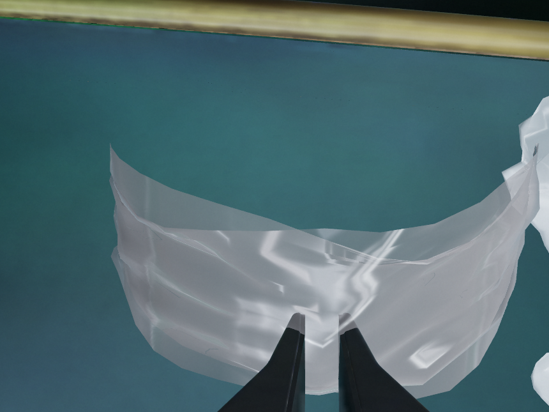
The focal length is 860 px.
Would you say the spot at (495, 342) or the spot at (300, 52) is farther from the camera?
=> The spot at (495, 342)
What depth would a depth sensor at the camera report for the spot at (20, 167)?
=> 29.8 cm
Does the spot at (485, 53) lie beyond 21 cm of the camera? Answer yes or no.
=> Yes
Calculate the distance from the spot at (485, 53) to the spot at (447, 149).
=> 3.4 cm
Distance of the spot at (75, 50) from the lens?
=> 27.7 cm
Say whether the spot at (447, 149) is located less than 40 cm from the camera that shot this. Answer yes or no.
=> Yes
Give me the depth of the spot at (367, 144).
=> 28.9 cm
